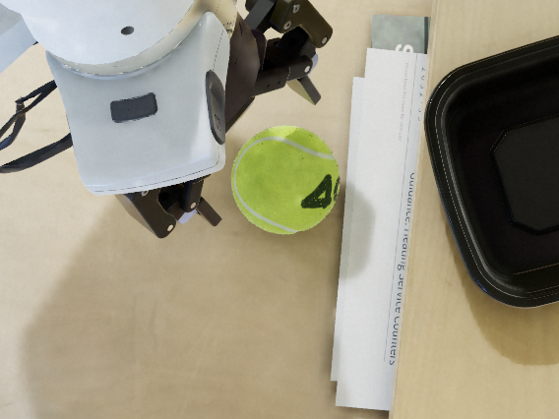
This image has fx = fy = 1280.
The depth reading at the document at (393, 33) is 33 in.
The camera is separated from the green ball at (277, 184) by 30 in.
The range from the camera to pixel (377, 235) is 32 in.
